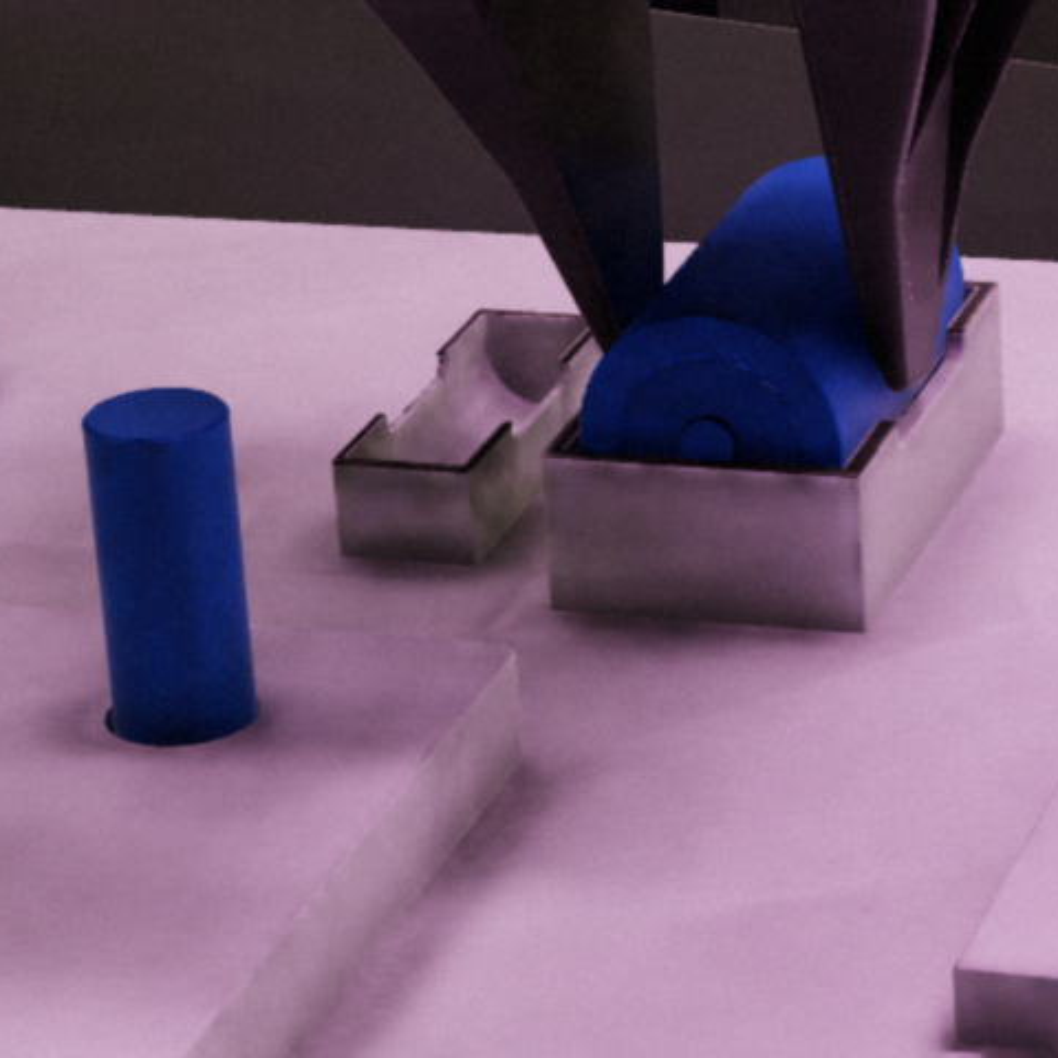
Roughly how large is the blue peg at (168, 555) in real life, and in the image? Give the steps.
Physical size ≈ 3.9 cm
Opposite edges: (152, 388), (188, 744)
Size in pixels = √((188 − 152)² + (744 − 388)²) = 358 px
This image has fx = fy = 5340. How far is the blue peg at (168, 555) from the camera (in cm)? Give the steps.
Distance = focal length × physical size ÷ size in pixels = 5340 × 3.9 ÷ 358 = 58.2 cm
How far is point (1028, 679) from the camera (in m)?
0.61
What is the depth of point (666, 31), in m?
0.88
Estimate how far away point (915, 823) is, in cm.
57.9
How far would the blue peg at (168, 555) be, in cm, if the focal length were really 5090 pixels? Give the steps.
Distance = focal length × physical size ÷ size in pixels = 5090 × 3.9 ÷ 358 = 55.4 cm
